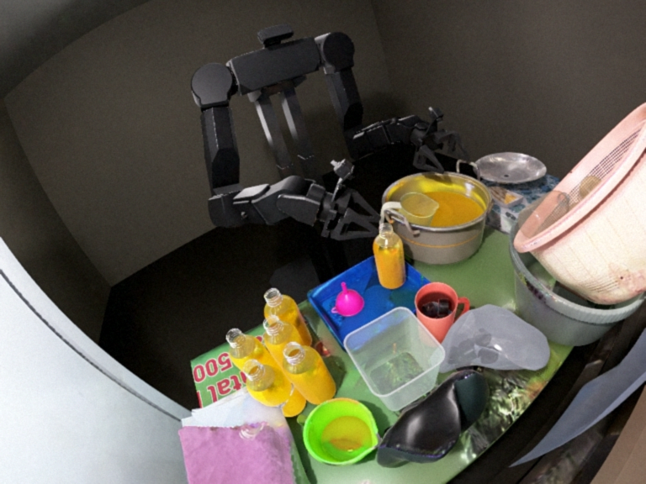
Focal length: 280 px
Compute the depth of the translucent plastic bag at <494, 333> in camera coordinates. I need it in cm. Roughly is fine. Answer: 32 centimeters
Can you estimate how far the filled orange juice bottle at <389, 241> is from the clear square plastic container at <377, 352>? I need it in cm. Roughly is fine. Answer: 21 centimeters
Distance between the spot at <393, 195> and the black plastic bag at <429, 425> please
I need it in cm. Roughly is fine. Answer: 58 centimeters
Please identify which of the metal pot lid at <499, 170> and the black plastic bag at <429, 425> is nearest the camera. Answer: the black plastic bag
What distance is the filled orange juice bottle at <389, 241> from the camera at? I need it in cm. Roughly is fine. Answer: 54 centimeters
